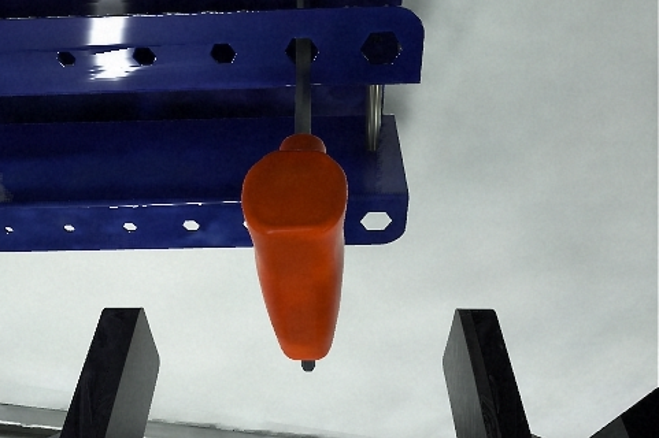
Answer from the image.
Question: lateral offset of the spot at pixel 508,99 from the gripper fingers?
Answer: 93 mm to the right.

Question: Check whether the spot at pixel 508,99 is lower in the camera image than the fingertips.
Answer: No.

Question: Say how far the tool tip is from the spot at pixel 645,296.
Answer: 325 mm.

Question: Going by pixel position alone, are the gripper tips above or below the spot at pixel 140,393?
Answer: Above.

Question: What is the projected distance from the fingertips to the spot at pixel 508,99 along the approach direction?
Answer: 147 mm.

